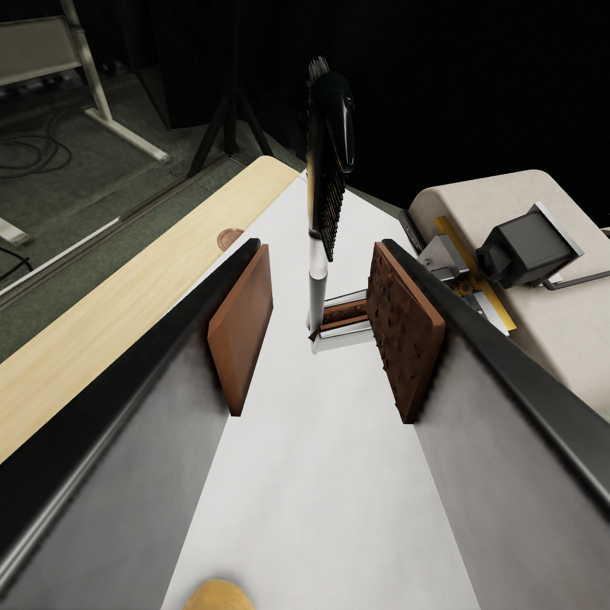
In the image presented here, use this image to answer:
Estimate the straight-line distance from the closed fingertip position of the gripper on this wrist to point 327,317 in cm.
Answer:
4.6

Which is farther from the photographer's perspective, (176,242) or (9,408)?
(176,242)

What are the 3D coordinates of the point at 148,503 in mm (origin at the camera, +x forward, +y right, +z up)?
(28, -17, -22)

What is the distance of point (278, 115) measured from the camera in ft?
5.182

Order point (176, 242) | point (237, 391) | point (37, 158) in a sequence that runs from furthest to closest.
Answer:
point (37, 158)
point (176, 242)
point (237, 391)

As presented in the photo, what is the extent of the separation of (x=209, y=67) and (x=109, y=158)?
730 mm

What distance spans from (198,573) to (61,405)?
0.690 ft

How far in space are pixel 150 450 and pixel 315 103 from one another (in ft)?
0.157

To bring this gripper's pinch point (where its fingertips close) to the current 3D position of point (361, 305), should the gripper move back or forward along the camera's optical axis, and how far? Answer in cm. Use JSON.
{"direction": "forward", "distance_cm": 4.2}

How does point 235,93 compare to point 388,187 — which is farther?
point 388,187

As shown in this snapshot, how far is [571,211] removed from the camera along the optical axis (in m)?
0.154

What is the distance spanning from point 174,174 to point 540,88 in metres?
1.769

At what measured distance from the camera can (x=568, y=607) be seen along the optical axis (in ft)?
0.066

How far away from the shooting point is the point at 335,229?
0.044 meters

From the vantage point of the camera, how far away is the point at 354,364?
350 millimetres

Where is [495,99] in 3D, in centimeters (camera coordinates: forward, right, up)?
(117.1, 88.4, 95.6)

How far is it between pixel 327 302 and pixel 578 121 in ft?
6.008

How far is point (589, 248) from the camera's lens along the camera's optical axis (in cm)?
14.2

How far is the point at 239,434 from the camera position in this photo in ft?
0.902

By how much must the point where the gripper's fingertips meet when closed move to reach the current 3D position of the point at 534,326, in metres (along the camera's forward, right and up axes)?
(0.032, 0.104, -0.020)

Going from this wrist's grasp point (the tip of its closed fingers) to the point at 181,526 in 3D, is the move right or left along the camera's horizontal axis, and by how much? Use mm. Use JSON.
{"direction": "left", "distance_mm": 22}

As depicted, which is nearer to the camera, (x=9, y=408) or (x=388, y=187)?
(x=9, y=408)

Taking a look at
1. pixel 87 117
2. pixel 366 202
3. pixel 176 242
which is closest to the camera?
pixel 176 242

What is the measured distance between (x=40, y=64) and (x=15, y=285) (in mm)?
932

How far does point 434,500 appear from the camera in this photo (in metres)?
0.298

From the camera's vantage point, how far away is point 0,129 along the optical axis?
1175 mm

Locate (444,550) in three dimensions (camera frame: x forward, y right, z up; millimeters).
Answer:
(277, 153, -269)
